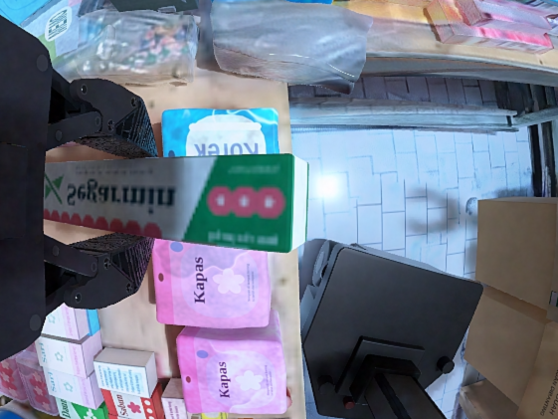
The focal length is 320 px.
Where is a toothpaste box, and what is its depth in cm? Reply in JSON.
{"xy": [204, 191], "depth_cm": 14.9}
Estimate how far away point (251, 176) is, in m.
0.140
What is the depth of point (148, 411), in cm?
31.2
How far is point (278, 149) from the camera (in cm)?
27.7
